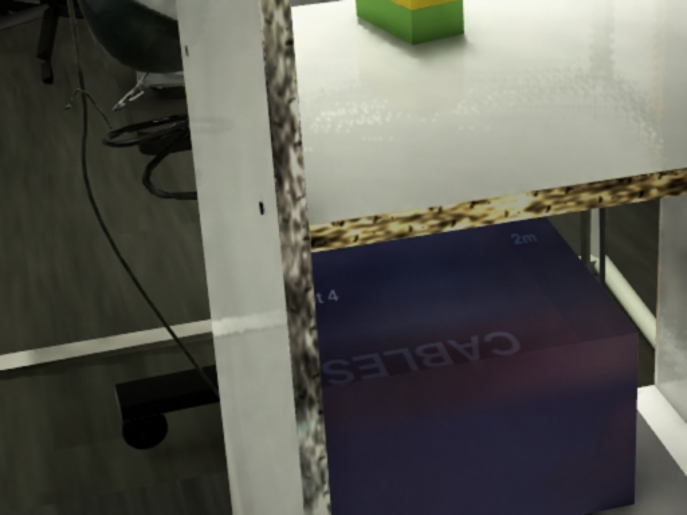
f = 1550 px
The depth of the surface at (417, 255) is 86 cm.
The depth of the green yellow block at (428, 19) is 82 cm.
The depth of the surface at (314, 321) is 65 cm.
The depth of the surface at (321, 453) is 68 cm.
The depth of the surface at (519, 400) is 78 cm.
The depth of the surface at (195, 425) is 256 cm.
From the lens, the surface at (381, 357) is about 77 cm away.
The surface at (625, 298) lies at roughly 280 cm from the camera.
